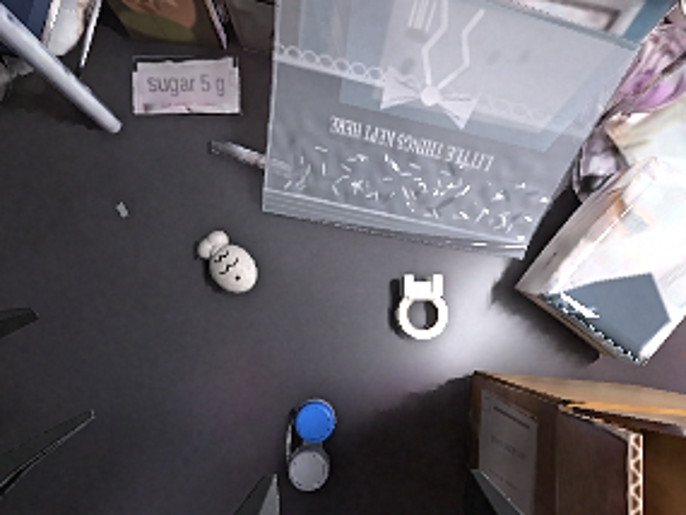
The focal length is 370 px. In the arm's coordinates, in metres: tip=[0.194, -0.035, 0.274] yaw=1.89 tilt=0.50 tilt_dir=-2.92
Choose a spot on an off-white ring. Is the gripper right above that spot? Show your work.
Off-white ring: at (424, 292)
Spot straight below the gripper: (345, 381)
Error right in the picture ~ 0.060 m
Error up in the picture ~ 0.070 m
Picture right, in the arm's axes = (cos(yaw), sin(yaw)) = (cos(1.89), sin(1.89)) = (-0.314, 0.949)
Picture up, in the arm's axes = (-sin(yaw), cos(yaw)) = (-0.949, -0.314)
Move = error right * picture right + error up * picture up = 0.060 * (-0.314, 0.949) + 0.070 * (-0.949, -0.314) = (-0.085, 0.035) m
New position = tip + move = (0.194, -0.035) + (-0.085, 0.035) = (0.109, 0.000) m
Distance to move = sqrt((-0.085)**2 + 0.035**2) = 0.092 m
Lined up (within 0.02 m)? 0.092 >= 0.02, so no
